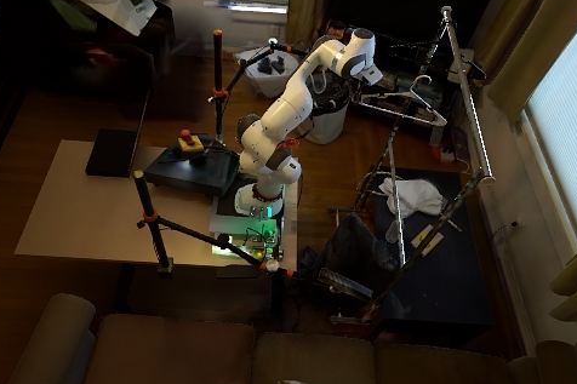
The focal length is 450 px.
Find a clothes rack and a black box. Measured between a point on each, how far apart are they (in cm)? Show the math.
Clothes rack: at (475, 131), depth ≈ 137.3 cm
Black box: at (226, 168), depth ≈ 211.1 cm
Gap across the image ≈ 87.9 cm
Depth gap = 211.1 - 137.3 = 73.8 cm
Total distance = √(gap across the image² + depth gap²) = √(87.9² + 73.8²) = 114.8 cm
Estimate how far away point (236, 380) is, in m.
1.965
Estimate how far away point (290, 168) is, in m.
1.815
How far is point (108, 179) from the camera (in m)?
2.189
